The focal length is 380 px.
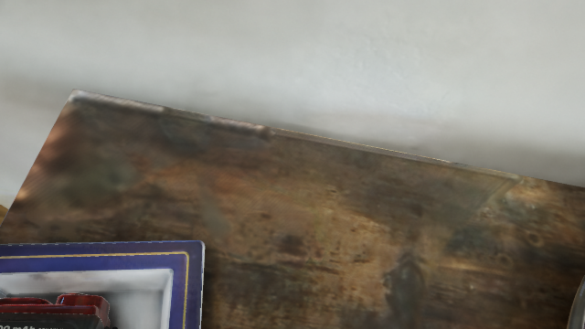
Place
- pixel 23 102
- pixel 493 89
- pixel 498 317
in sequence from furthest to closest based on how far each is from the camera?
pixel 23 102 → pixel 498 317 → pixel 493 89

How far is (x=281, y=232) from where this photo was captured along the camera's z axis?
26.4 cm

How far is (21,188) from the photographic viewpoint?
26.1 centimetres

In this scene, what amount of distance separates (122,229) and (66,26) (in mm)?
135

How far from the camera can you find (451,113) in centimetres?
25.3

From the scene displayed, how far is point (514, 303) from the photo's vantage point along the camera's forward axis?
0.840 ft

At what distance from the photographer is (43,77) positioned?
29.7cm

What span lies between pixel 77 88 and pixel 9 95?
0.260ft

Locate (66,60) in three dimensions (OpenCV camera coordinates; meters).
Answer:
(-0.161, -0.074, 0.273)

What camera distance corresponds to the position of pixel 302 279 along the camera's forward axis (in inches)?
9.88

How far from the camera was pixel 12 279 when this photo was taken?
0.217 meters

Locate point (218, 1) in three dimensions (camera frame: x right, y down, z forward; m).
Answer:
(-0.039, -0.087, 0.204)

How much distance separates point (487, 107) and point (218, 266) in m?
0.200

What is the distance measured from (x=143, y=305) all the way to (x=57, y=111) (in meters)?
0.210

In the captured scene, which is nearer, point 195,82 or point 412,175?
point 195,82

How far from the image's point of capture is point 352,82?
243 mm

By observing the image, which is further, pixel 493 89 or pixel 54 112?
pixel 54 112

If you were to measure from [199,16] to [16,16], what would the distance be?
0.125 m

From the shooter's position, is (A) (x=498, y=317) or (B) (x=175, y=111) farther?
(B) (x=175, y=111)

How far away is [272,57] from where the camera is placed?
0.770ft

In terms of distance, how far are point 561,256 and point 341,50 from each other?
0.714 feet

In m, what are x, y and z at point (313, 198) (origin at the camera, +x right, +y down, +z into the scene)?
(0.016, 0.025, 0.277)

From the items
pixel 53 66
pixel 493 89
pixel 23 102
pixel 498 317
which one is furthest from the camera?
pixel 23 102
